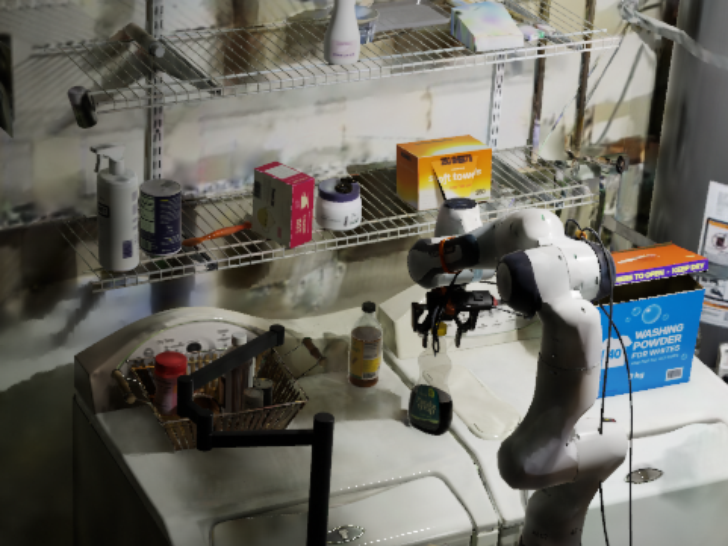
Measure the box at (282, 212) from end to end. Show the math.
Physical size ≈ 16.5 cm
Edges: (281, 243), (284, 164)
Size in the image = √((284 − 281)² + (243 − 164)²) = 79 px
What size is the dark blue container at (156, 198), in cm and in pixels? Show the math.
Physical size ≈ 15.9 cm
Edges: (160, 178), (160, 255)
Size in the image = 255 − 178 = 77 px
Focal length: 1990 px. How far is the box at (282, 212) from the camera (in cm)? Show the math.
Depth = focal length × physical size / size in the image = 1990 × 16.5 / 79 = 415.6 cm
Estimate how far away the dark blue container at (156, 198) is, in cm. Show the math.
Depth = focal length × physical size / size in the image = 1990 × 15.9 / 77 = 410.9 cm
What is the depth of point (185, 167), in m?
4.354
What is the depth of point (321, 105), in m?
4.464
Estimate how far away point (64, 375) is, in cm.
444.1
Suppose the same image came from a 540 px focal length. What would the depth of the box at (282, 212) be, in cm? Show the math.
Depth = focal length × physical size / size in the image = 540 × 16.5 / 79 = 112.8 cm
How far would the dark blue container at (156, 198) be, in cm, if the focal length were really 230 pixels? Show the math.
Depth = focal length × physical size / size in the image = 230 × 15.9 / 77 = 47.5 cm
